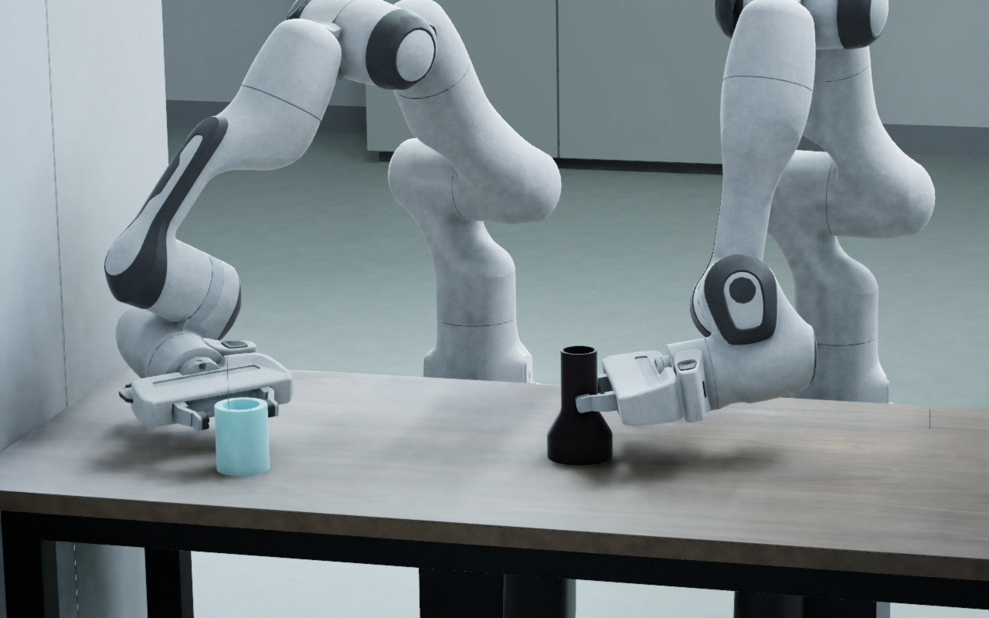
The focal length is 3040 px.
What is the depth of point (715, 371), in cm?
363.6
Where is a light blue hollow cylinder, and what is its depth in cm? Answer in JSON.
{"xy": [236, 446], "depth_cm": 362.6}
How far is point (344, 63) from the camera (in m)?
3.878
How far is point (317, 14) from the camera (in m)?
3.896
